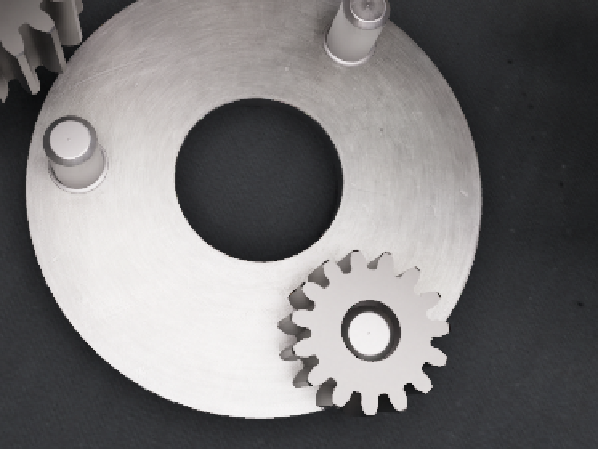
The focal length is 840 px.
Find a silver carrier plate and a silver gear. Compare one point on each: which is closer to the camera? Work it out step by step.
Silver carrier plate: at (127, 284), depth: about 23.8 cm
Silver gear: at (32, 20), depth: about 17.9 cm
Compare the depths: 17.9 < 23.8
Closer to the camera: silver gear
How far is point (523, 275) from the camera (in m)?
0.26
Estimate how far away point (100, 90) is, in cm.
25.5
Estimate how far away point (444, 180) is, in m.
0.26
